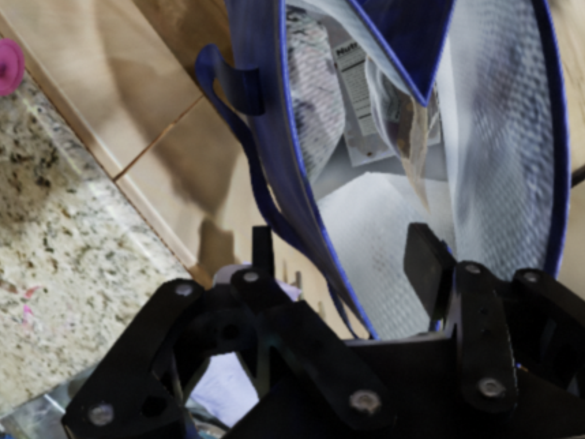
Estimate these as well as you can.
The scene depth at the pink cup at [4, 82] is 32cm.
Between the surface at [210, 301] and the surface at [506, 74], the greater distance from the camera belongs to the surface at [506, 74].
Comparing the surface at [251, 42] with the surface at [453, 325], the nearer to the camera is the surface at [453, 325].
Of the surface at [224, 411] and the surface at [491, 18], the shallower in depth is the surface at [491, 18].
The distance between the lens and the surface at [529, 141] is 24cm.
